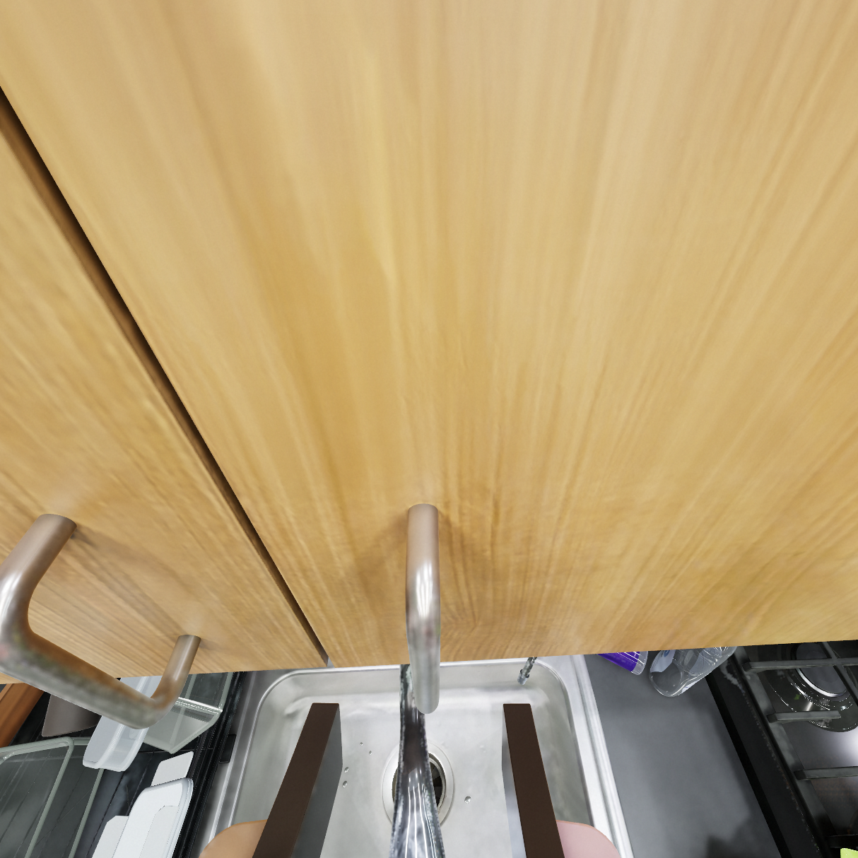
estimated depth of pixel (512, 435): 107 mm
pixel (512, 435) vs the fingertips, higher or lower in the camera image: Higher
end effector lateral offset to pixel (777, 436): Right 96 mm
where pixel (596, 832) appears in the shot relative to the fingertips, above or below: Below
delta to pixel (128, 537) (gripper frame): Left 93 mm, then up 44 mm, then forward 23 mm
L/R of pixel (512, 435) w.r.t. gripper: Right
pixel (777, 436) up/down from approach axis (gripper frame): Up 80 mm
